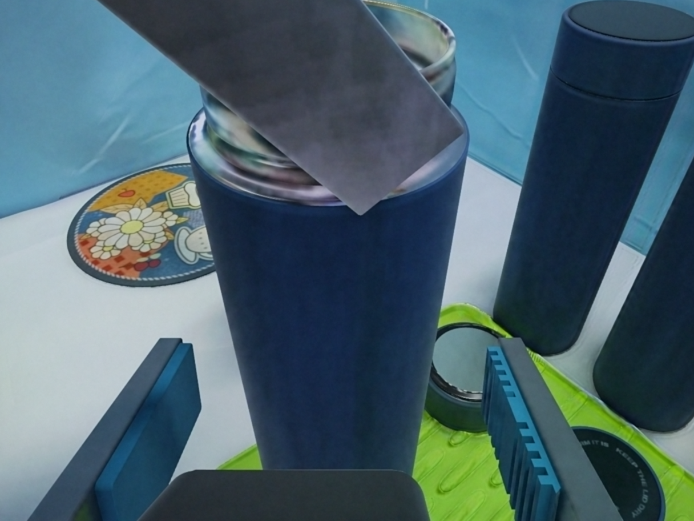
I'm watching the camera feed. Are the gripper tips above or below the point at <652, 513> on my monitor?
Above.
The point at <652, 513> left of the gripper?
No.
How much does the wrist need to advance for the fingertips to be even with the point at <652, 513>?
7 centimeters.
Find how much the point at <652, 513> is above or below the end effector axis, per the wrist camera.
13 centimeters down.
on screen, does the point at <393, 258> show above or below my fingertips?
Above.
